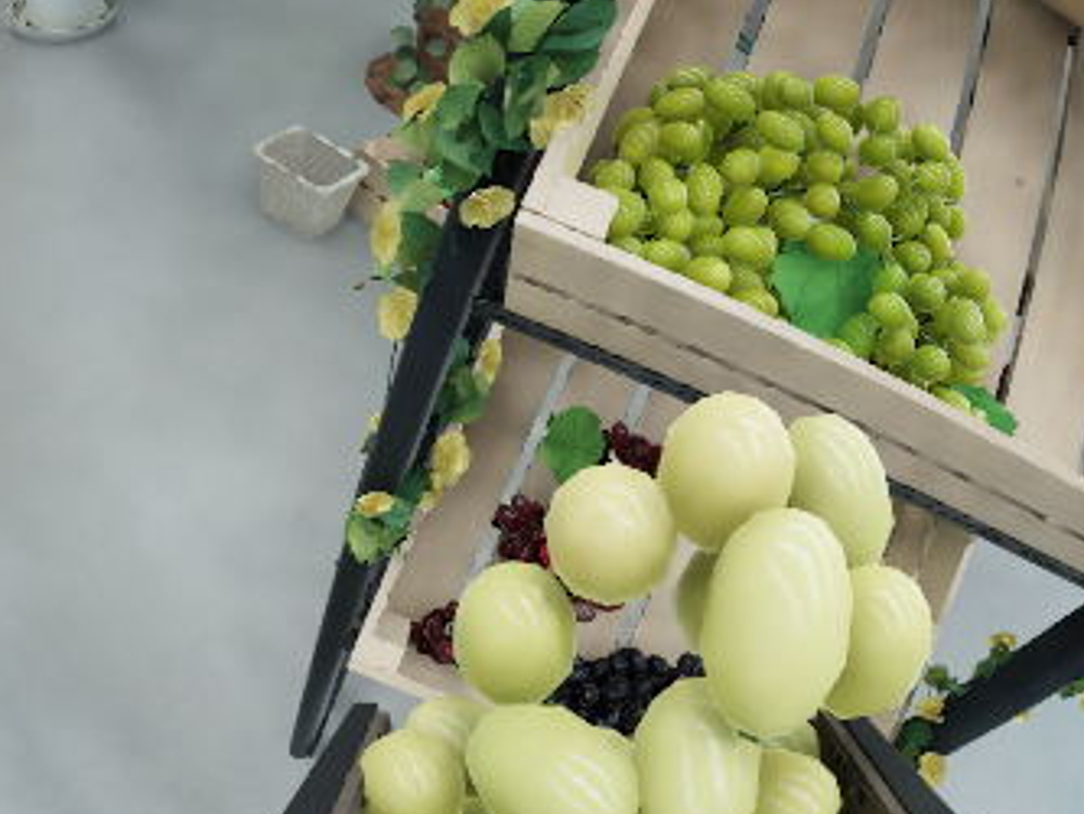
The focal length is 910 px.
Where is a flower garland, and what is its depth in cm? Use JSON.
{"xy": [369, 529], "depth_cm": 60.4}
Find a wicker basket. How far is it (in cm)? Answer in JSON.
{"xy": [294, 161], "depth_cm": 161.8}
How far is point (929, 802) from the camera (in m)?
0.11
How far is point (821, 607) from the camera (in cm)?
9.5
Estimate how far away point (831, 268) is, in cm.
42.3
